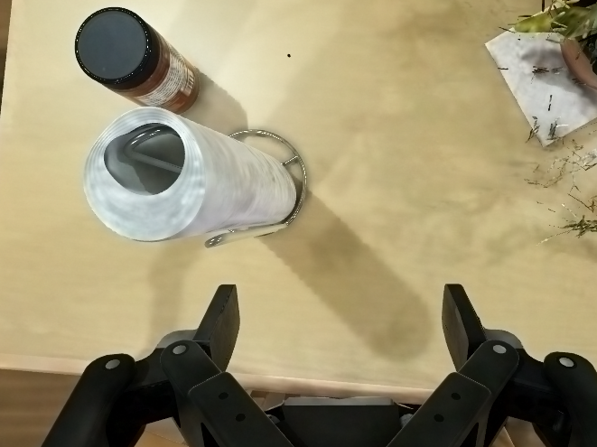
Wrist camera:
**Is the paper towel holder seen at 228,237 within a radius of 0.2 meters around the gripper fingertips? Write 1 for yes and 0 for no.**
1

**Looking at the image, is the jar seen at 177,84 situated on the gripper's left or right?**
left

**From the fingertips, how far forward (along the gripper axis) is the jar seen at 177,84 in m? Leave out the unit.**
0.315

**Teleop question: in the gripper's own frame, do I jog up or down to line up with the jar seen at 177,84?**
up

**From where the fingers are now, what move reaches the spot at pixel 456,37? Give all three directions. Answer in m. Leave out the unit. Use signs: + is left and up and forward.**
(-0.136, 0.098, 0.391)

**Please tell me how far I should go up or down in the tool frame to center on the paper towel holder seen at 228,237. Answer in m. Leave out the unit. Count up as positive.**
-0.022

